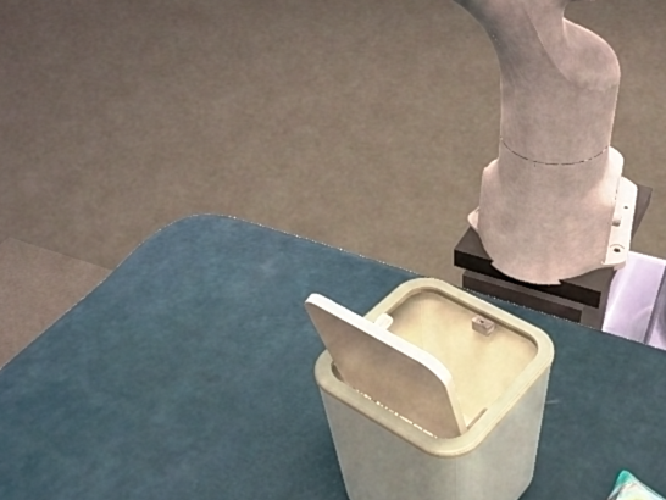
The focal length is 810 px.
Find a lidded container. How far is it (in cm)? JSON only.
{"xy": [464, 442], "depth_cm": 54.3}
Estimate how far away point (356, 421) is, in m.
0.58
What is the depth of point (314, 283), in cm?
90.3
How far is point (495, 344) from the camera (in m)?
0.66
